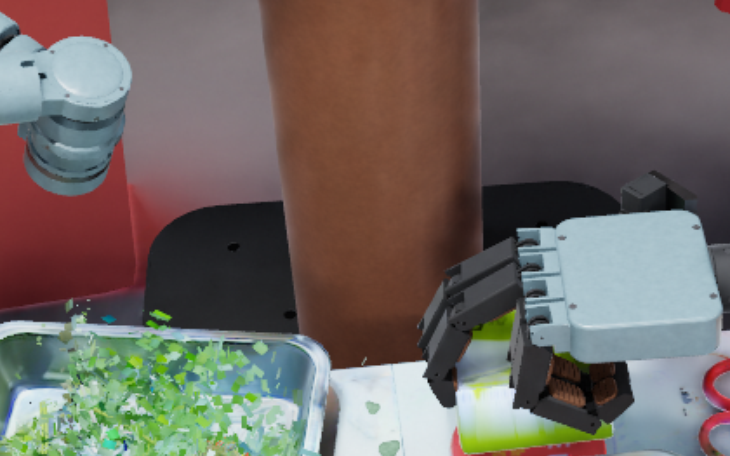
depth of point (318, 84) ... 133 cm
Euclidean point (470, 289)–point (539, 303) ... 6 cm
point (272, 383) depth ... 134 cm
point (470, 289) camera distance ... 121 cm
depth at point (179, 274) ... 181 cm
dist point (395, 336) to point (318, 84) ... 27 cm
point (395, 336) depth from viewpoint ... 151 cm
